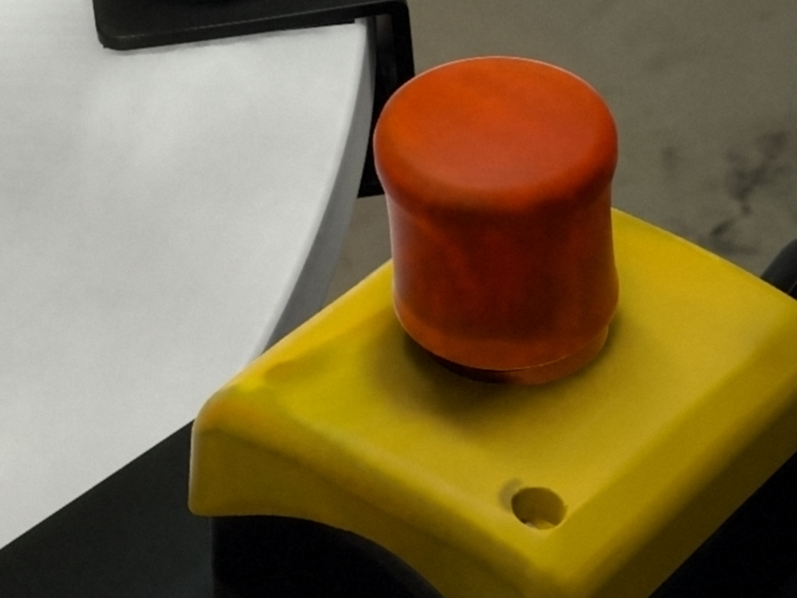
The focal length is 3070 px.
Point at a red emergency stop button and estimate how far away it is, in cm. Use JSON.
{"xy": [480, 284], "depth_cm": 47.4}
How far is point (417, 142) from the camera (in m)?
0.471
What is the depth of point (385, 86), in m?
0.918
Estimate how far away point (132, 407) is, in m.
0.741
